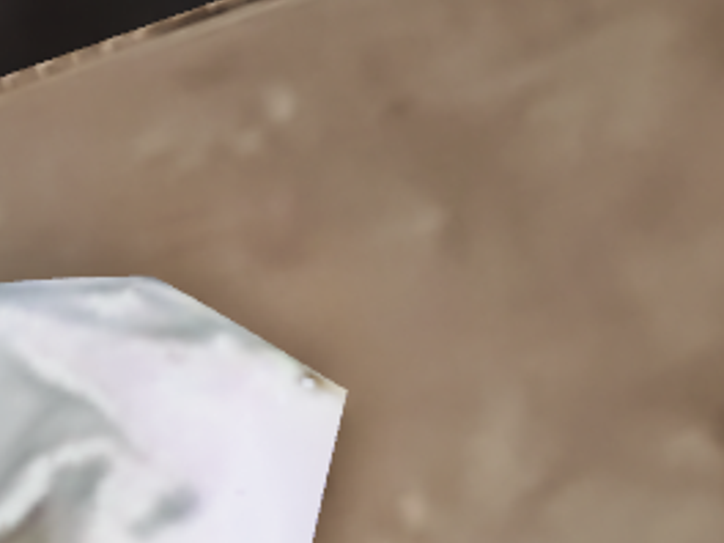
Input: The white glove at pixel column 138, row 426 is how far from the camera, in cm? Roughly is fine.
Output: It's about 117 cm away.
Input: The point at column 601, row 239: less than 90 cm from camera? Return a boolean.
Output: false
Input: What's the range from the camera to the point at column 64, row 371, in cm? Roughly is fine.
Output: It's about 118 cm away.
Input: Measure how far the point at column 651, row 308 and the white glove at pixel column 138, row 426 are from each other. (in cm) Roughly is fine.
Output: That's roughly 8 cm.
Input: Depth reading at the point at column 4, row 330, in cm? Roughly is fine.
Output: I'd estimate 118 cm.
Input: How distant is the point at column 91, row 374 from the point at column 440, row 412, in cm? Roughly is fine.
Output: I'd say 5 cm.
